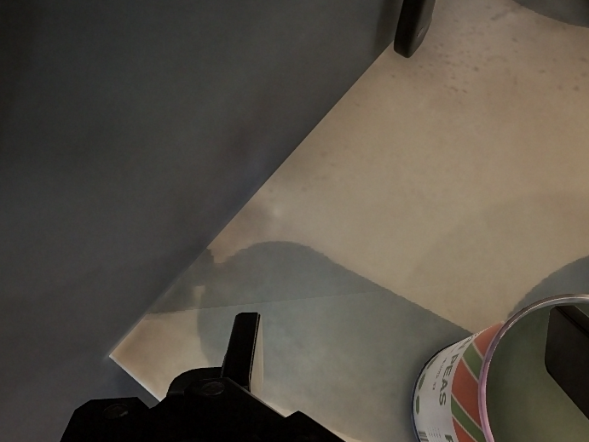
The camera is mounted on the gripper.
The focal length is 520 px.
Point (442, 400) has a depth from the camera of 21 cm.
The straight-line distance between point (142, 100) and point (442, 400) is 16 cm.
Of point (205, 158) and point (291, 133), the one nearer the lens is point (205, 158).
Between point (153, 278) and point (224, 105), the lens is nearest to point (224, 105).
From where the picture was taken, point (548, 347) is about 15 cm away.
The range from the camera to point (142, 100) is 17 cm.
The 3D distance between point (224, 105) and point (291, 133) comes to 9 cm.
Point (205, 158) and point (548, 347) are 15 cm apart.
